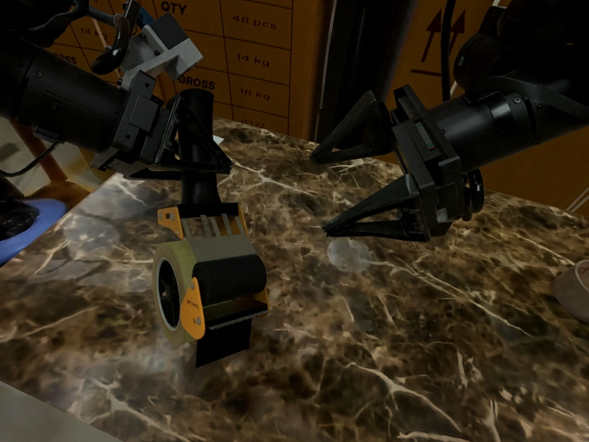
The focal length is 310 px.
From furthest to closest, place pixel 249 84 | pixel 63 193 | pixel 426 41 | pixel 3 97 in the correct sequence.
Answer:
pixel 63 193, pixel 249 84, pixel 426 41, pixel 3 97

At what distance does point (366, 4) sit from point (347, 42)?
0.713ft

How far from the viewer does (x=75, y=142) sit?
235mm

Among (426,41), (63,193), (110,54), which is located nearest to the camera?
(110,54)

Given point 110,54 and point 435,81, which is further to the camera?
point 435,81

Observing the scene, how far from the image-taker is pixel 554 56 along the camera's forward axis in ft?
0.671

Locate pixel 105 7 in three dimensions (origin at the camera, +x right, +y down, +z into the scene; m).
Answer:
(-0.521, -0.589, 0.843)

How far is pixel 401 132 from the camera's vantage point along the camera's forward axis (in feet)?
0.726

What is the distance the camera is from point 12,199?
2.787ft

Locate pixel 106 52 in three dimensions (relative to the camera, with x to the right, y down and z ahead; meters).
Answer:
(-0.155, -0.139, 0.253)

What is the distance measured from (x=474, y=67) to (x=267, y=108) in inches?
29.26

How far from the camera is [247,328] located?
0.299m

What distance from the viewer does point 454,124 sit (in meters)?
0.214

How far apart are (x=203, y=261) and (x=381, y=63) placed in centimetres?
140.3

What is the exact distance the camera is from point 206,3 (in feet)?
2.570

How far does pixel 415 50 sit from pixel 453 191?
0.647 metres

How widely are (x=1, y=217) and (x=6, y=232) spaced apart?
0.059 m

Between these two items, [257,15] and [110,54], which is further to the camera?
[257,15]

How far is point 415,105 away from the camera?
23.2 centimetres

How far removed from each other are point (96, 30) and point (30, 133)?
1.203ft

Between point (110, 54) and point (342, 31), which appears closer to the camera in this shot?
point (110, 54)

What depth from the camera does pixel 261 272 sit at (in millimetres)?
271

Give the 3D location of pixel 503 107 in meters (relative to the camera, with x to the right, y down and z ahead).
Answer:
(0.140, -0.076, 0.205)
